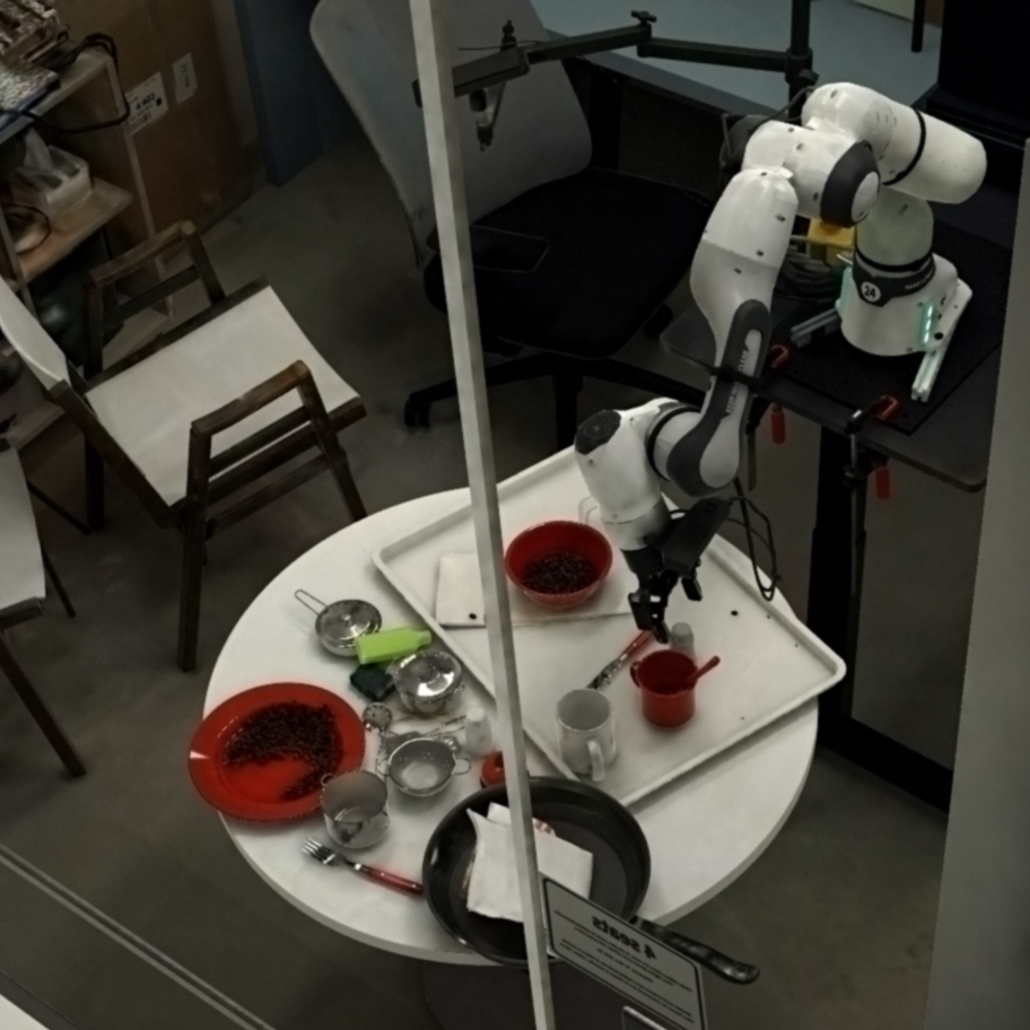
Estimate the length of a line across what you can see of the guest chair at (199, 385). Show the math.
True size: about 53.3 cm
Endpoints: (84, 459), (296, 324)
Apparent size = sqrt((296 - 84)^2 + (459 - 324)^2) = 251 px
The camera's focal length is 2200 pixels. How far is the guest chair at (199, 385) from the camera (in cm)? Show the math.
Distance from the camera = focal length * true size / apparent size = 2200 * 53.3 / 251 = 467.2 cm
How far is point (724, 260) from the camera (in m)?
2.830
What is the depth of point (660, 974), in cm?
219.1
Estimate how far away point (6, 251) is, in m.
4.420
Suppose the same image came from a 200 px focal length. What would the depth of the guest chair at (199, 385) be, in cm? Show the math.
Distance from the camera = focal length * true size / apparent size = 200 * 53.3 / 251 = 42.5 cm
